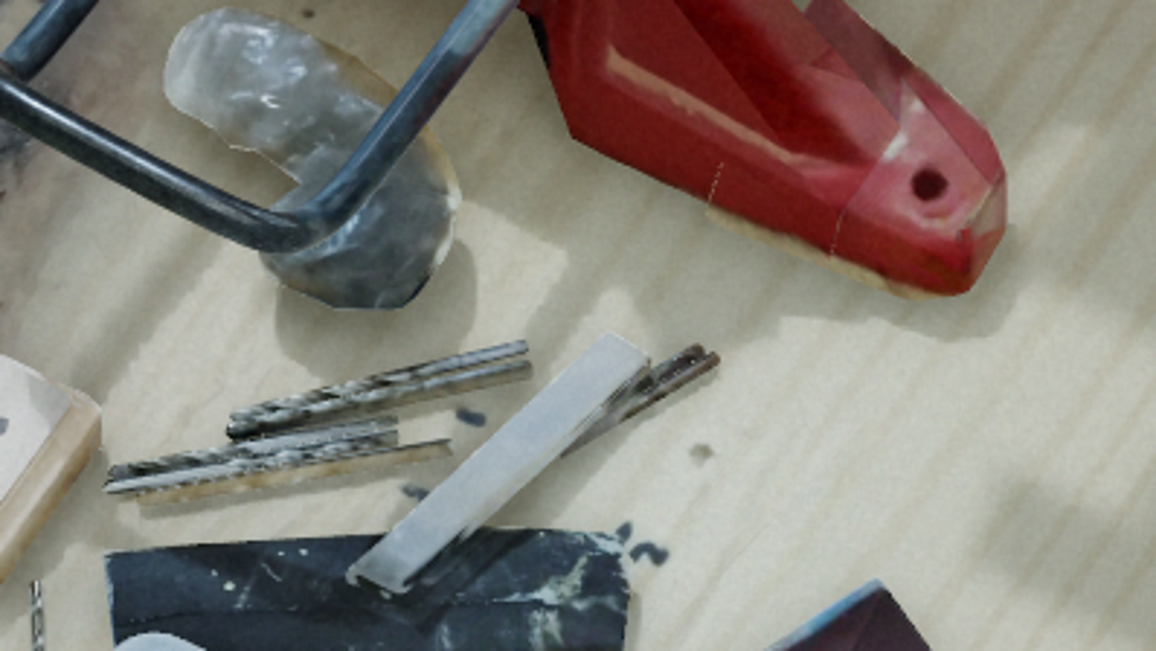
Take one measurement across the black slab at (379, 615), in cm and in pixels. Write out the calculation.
Real size ≈ 12.0 cm
Edges: (110, 631), (630, 601)
Size in pixels = √((630 − 110)² + (631 − 601)²) = 521 px
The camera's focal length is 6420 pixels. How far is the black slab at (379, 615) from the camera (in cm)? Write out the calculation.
Distance from the camera = focal length × real size ÷ size in pixels = 6420 × 12.0 ÷ 521 = 147.9 cm
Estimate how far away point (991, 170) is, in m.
1.545
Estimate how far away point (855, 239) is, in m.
1.540
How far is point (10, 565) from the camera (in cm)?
148.3
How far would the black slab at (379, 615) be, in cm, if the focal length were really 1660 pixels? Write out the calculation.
Distance from the camera = focal length × real size ÷ size in pixels = 1660 × 12.0 ÷ 521 = 38.2 cm
